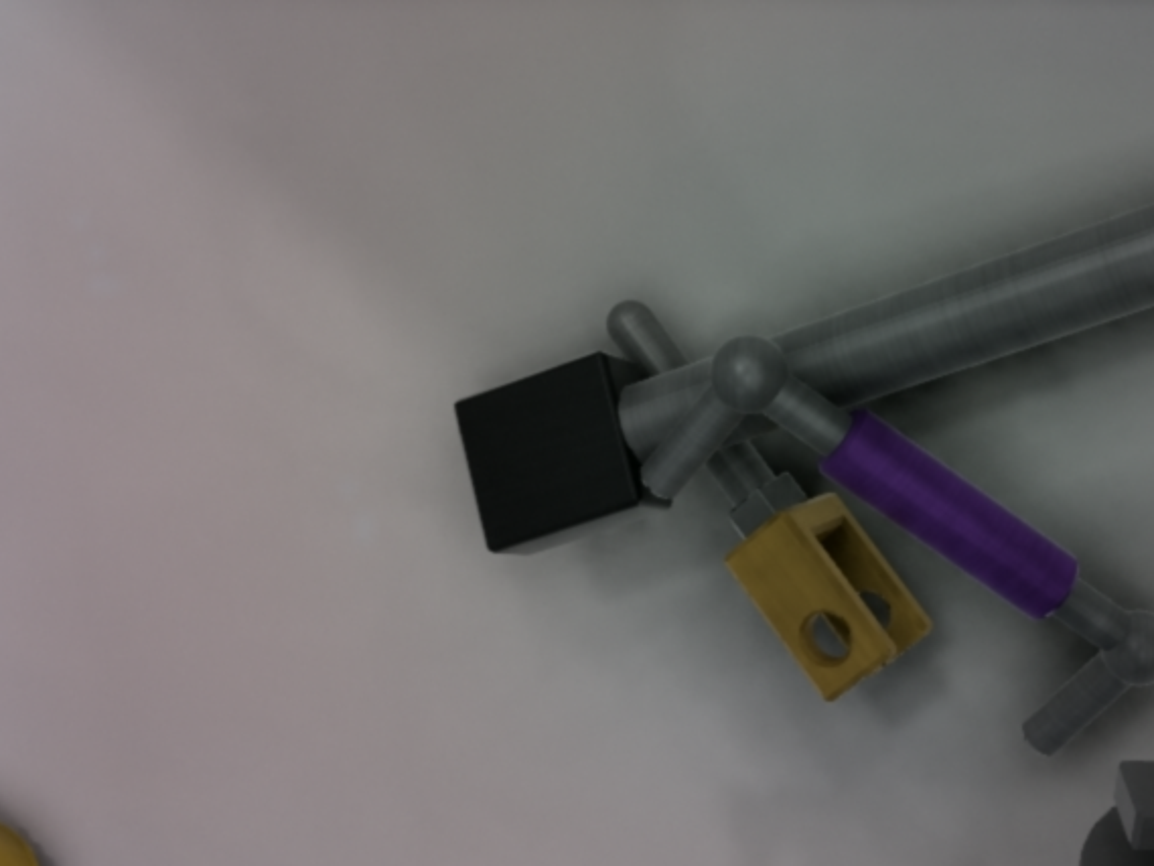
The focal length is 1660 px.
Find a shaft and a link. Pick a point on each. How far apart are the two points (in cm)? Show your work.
Shaft: pixel (1116, 256), depth: about 19.9 cm
Link: pixel (956, 522), depth: about 20.9 cm
Difference in the image plane: about 3.7 cm
Depth difference = 20.9 - 19.9 = 1.0 cm
Distance = sqrt(difference in the image plane^2 + depth difference^2) = sqrt(3.7^2 + 1.0^2) = 3.8 cm
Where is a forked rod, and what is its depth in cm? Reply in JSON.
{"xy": [804, 536], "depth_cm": 21.7}
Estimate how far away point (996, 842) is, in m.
0.24
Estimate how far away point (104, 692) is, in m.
0.29
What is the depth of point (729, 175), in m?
0.23
